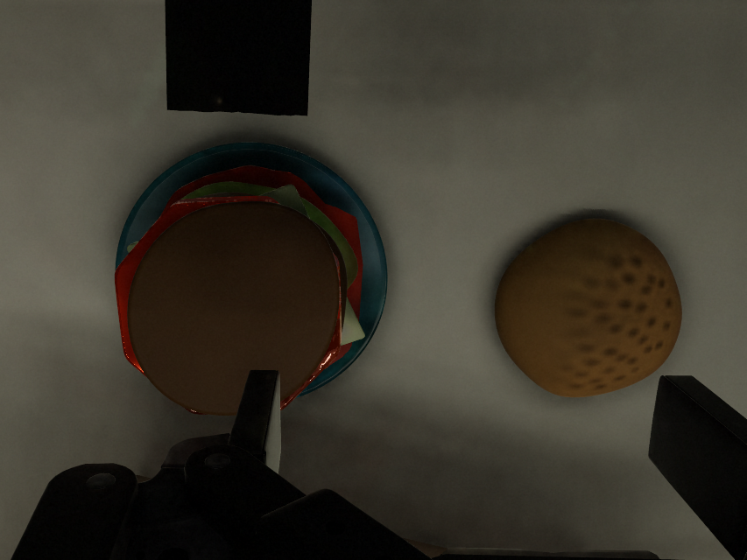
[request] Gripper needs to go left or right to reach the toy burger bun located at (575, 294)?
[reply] Right.
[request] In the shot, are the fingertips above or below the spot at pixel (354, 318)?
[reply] Below.
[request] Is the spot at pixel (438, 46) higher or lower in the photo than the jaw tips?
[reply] Higher.
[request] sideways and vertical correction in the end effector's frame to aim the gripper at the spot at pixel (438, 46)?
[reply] Right 0.6 cm / up 8.5 cm.
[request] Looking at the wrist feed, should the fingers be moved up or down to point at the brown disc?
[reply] Up.
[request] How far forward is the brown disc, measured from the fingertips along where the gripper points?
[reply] 2.7 cm.
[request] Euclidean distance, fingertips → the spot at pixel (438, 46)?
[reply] 12.7 cm.
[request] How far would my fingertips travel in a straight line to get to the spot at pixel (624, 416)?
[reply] 14.4 cm.
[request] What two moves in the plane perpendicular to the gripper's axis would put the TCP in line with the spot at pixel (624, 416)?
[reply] Right 9.0 cm / down 5.7 cm.
